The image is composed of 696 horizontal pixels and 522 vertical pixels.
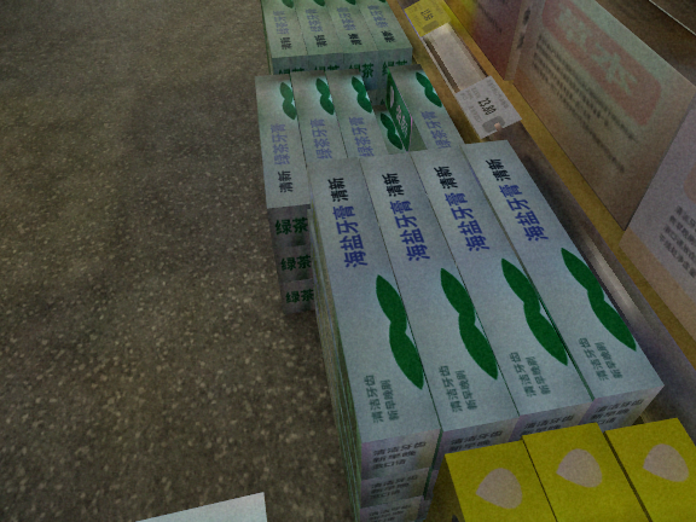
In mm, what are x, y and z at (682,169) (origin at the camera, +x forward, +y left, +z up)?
(327, -203, 55)

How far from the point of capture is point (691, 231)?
328 mm

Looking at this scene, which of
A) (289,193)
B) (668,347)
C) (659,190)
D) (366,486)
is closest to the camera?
(366,486)

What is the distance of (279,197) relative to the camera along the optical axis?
45.6cm

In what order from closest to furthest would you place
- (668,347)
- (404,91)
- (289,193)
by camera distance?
(668,347) → (289,193) → (404,91)

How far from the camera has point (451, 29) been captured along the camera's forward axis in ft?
2.027

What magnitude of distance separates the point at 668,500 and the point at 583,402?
0.054 meters

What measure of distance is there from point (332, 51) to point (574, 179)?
0.321m

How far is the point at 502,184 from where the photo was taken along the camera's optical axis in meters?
0.392

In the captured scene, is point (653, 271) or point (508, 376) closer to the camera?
point (508, 376)

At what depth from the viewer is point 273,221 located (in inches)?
18.05

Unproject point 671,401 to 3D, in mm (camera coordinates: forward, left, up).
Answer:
(309, -186, -81)

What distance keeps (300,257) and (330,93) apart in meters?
0.192

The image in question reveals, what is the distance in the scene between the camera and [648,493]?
0.243m

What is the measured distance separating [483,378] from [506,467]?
46mm

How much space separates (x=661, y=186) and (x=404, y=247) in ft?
0.557

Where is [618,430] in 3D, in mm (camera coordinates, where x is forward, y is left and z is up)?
(263, -132, -83)

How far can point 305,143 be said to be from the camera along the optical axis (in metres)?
0.509

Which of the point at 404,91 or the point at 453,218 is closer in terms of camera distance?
the point at 453,218

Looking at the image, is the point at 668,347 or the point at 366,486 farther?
the point at 668,347

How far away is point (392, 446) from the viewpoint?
269 mm

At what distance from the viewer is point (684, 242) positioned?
0.335 m

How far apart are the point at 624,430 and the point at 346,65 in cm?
50.3
